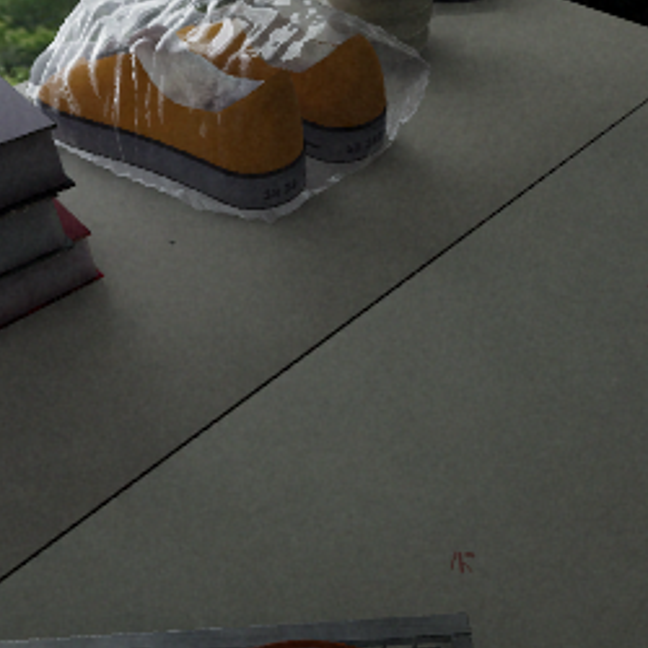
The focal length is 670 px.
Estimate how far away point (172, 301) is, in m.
0.41
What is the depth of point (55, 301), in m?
0.41
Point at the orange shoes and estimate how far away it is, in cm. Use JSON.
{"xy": [301, 99], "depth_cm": 42.6}
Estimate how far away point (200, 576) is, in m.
0.30
